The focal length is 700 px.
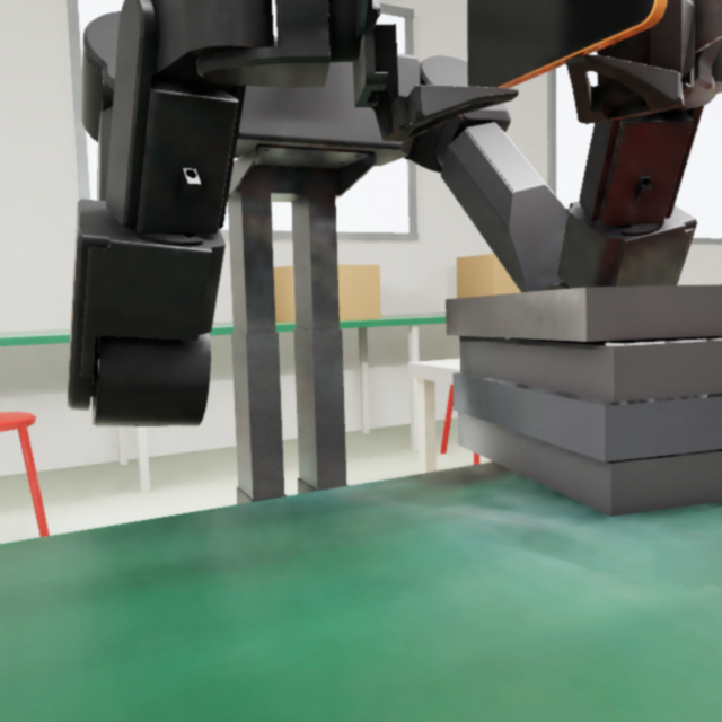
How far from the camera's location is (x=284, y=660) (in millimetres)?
264

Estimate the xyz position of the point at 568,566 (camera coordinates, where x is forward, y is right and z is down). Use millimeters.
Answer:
(345, 102, 101)

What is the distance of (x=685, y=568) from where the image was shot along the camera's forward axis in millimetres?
340

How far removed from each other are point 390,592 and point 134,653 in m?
0.113

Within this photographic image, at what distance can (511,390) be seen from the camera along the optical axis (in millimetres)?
517

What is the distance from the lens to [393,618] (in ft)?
0.969

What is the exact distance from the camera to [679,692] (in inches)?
9.30

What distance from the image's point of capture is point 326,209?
0.971 m

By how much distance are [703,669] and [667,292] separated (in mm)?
244

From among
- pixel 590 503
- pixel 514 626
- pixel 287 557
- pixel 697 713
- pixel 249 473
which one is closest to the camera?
pixel 697 713

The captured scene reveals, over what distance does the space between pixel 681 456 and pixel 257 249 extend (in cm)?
63.9

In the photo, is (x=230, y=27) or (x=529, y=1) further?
(x=529, y=1)

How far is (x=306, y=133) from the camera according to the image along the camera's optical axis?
81.6 cm

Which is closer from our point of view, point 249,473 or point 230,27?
point 230,27

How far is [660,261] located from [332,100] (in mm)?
411

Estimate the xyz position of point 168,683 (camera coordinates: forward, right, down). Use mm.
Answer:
(251, -68, 115)

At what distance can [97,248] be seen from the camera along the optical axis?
489mm
